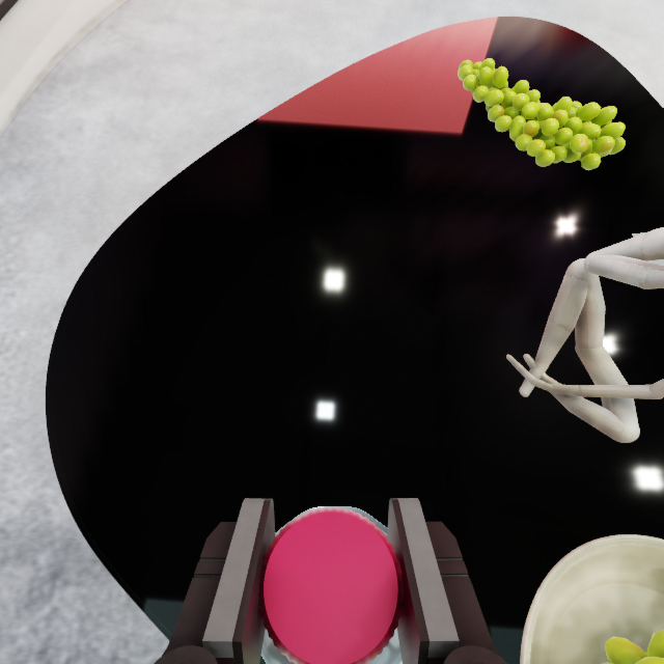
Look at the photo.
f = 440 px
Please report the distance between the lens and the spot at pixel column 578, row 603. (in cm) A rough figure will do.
32 cm

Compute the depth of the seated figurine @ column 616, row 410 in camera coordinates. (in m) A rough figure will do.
0.38 m

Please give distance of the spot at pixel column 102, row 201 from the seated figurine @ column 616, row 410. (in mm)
1091 mm

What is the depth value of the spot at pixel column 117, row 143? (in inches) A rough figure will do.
45 in

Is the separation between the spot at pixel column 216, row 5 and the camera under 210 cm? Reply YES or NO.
YES

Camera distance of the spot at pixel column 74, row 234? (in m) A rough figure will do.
0.98 m

